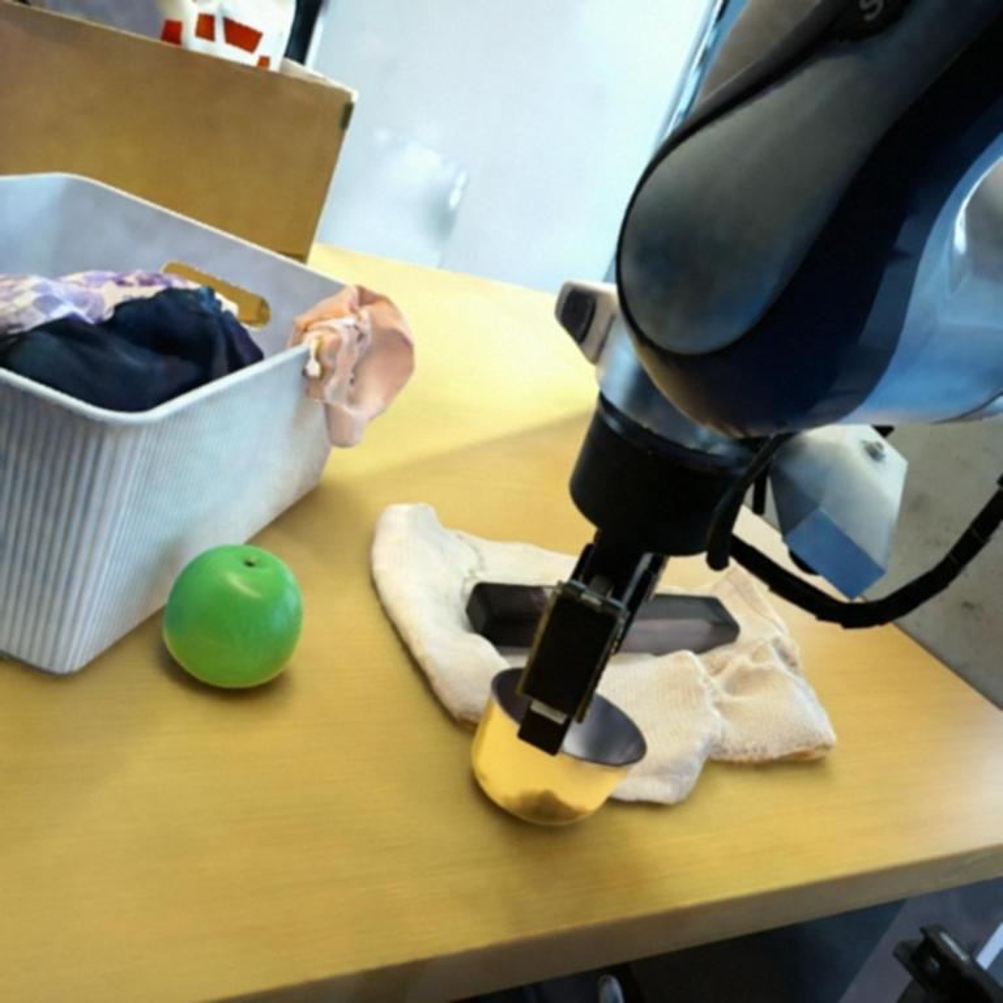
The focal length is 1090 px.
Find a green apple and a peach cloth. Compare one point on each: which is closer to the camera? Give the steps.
Green apple: pixel (216, 602), depth ≈ 58.8 cm
Peach cloth: pixel (344, 365), depth ≈ 74.2 cm
Comparison: 58.8 < 74.2
Closer: green apple
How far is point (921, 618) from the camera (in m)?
1.04
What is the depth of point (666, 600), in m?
0.81
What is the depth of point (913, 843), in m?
0.72
